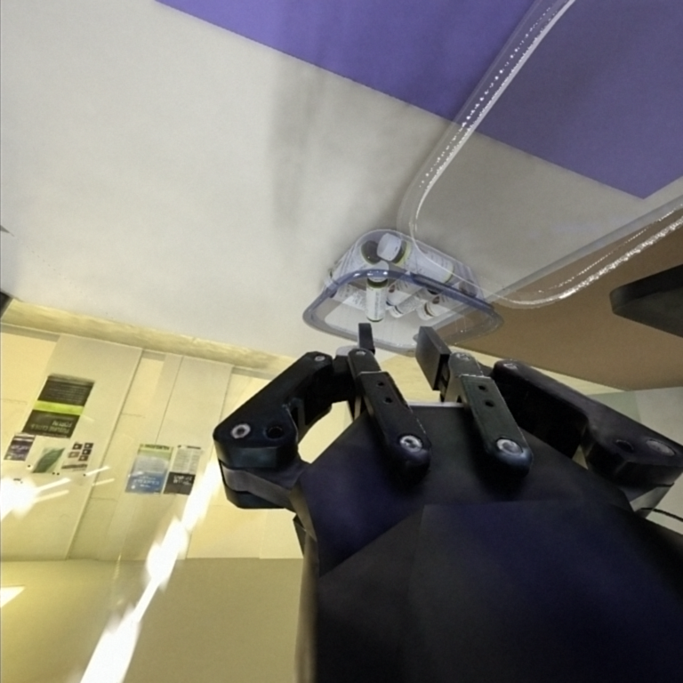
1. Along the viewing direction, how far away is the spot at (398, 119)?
16.5 cm, roughly.
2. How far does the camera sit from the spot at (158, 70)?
Depth: 15.7 cm.
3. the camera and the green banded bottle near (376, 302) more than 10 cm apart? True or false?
True.
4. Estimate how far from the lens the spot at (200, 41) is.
Maybe 14.2 cm.
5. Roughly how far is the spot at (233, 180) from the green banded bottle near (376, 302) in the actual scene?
Roughly 17.7 cm in a straight line.
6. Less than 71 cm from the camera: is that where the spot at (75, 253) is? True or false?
True.
